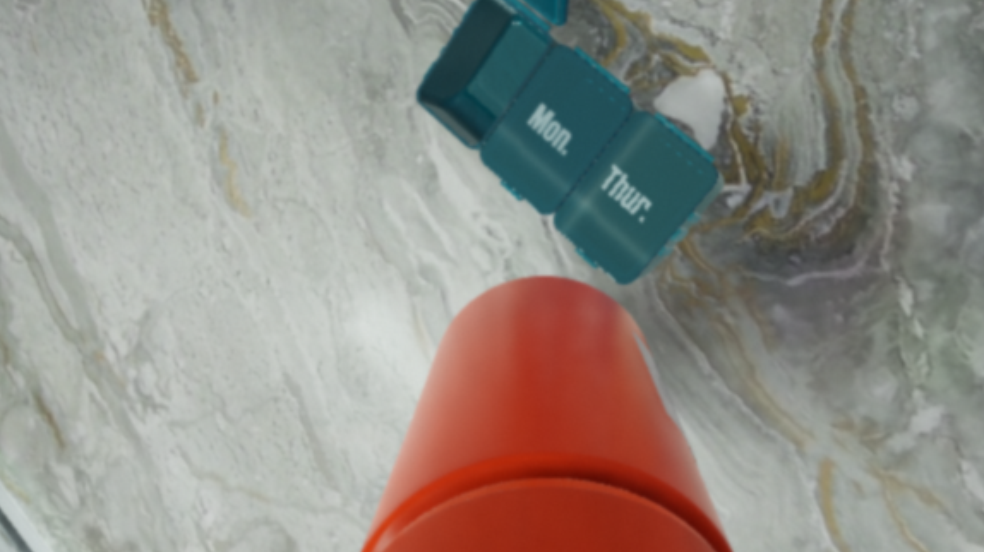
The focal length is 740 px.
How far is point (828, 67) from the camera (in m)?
0.20
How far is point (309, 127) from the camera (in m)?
0.26
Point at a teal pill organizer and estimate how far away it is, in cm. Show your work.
Location: (540, 143)
Edges: (515, 197), (613, 77)
Size in pixels = √((613 − 515)² + (197 − 77)²) = 155 px
Actual size ≈ 4.1 cm
Depth = focal length × actual size / size in pixels = 740 × 4.1 / 155 = 19.6 cm
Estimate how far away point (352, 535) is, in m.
0.26
